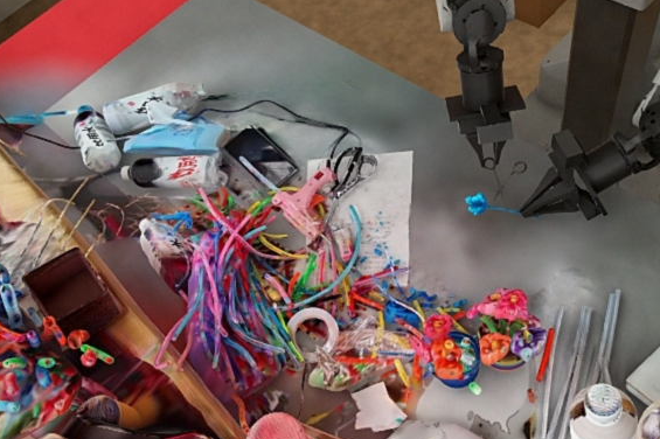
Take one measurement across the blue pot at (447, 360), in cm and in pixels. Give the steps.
Actual size ≈ 6.9 cm
Edge pixels: (429, 370), (466, 334)
Size in pixels = √((466 − 429)² + (370 − 334)²) = 52 px
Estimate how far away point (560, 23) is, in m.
2.165
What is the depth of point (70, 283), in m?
0.854
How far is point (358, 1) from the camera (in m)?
2.412
